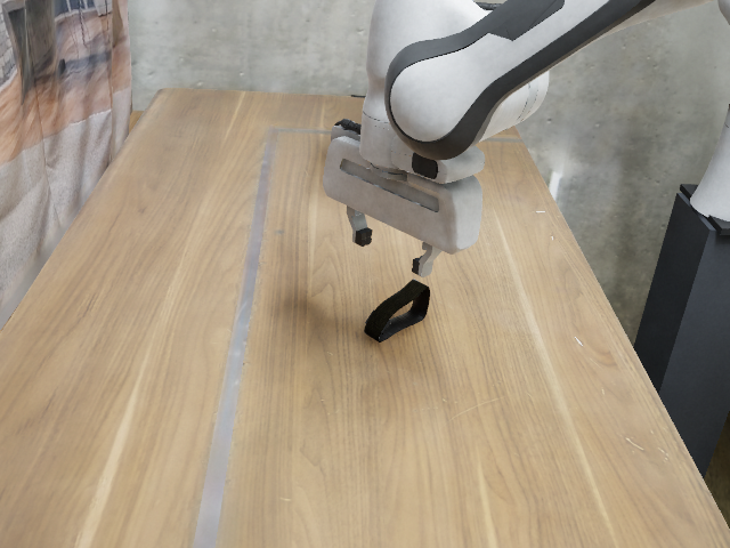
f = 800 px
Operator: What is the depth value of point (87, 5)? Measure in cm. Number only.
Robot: 121.1
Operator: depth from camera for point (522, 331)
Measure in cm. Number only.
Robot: 96.9
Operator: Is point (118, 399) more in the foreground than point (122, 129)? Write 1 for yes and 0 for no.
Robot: 1
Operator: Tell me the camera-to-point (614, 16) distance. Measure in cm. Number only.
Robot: 57.1
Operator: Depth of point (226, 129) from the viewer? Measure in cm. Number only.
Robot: 150.0
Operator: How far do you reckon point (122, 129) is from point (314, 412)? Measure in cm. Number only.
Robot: 87.3
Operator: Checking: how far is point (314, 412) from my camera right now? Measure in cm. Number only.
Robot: 81.7
